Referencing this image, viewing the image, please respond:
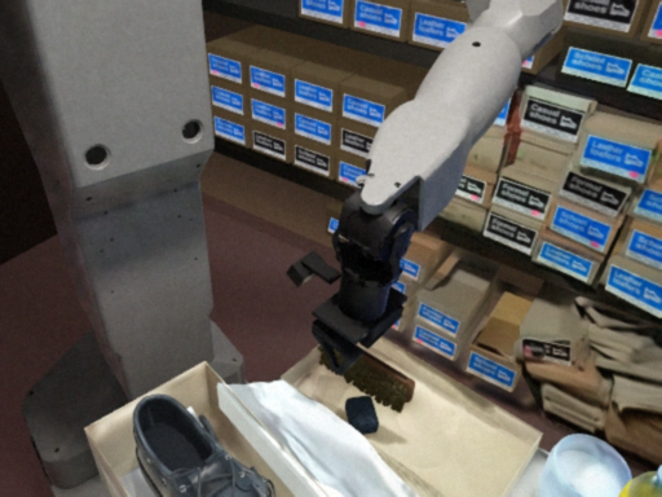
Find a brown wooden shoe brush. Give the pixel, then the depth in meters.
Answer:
[395, 395], 0.794 meters

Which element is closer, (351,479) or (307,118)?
(351,479)

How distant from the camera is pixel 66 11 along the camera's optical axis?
569 millimetres

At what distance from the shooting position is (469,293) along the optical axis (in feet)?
5.779

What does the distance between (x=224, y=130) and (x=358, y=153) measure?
1.711ft

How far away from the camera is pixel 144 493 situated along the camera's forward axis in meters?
0.700

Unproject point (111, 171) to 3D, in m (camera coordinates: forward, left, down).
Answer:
(0.687, 0.260, -0.091)

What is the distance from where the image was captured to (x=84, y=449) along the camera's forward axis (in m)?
1.227

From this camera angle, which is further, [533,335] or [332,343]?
[533,335]

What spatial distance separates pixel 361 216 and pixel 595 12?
2.908 feet

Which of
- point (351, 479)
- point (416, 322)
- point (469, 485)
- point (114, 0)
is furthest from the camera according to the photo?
point (416, 322)

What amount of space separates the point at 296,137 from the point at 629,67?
0.923 metres

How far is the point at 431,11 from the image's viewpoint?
1338 mm

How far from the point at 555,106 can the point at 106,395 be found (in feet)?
3.802

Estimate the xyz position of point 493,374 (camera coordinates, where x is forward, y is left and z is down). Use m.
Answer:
(1.706, -0.478, 0.372)

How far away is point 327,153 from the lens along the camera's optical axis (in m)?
1.718

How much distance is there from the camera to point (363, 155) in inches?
64.86

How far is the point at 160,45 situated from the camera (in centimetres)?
64.5
